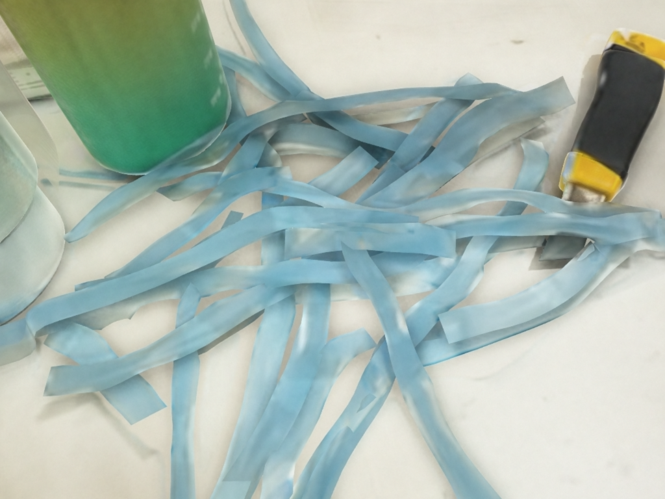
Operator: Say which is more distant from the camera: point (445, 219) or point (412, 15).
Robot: Point (412, 15)
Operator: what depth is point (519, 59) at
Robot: Roughly 40.9 centimetres
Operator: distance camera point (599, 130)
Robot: Roughly 33.8 centimetres
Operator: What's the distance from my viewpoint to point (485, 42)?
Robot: Roughly 42.3 centimetres
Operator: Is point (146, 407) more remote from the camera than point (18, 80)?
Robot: No
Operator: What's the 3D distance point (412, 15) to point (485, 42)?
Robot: Roughly 6.4 centimetres
